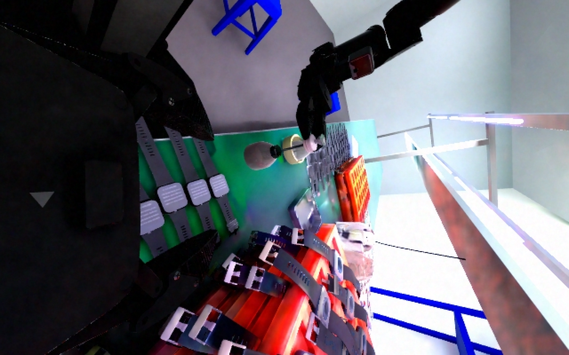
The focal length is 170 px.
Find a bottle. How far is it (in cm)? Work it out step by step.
Location: (260, 155)
Opposite edges: (258, 142), (267, 167)
Span in the image = √((267 - 258)² + (167 - 142)²) = 27 px
Physical span ≈ 6.2 cm
Depth = focal length · physical span / span in the image = 170 · 6.2 / 27 = 39.0 cm
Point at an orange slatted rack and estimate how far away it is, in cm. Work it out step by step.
Location: (356, 179)
Opposite edges: (352, 162), (363, 220)
Span in the image = √((363 - 352)² + (220 - 162)²) = 59 px
Physical span ≈ 36.6 cm
Depth = focal length · physical span / span in the image = 170 · 36.6 / 59 = 105.5 cm
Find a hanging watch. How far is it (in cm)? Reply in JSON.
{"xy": [268, 280], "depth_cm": 19.2}
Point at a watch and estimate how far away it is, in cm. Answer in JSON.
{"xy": [167, 202], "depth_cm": 25.2}
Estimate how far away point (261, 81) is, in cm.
172.3
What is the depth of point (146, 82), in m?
0.093
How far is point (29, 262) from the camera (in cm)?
4.0
